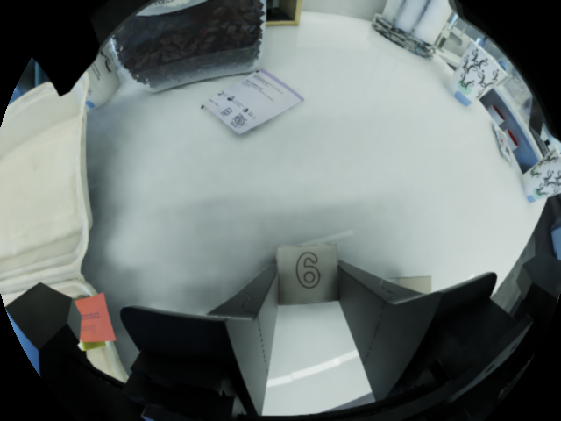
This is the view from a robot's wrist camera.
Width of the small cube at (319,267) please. Approx. 3.0 cm.
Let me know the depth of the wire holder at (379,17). Approx. 25.7 cm.
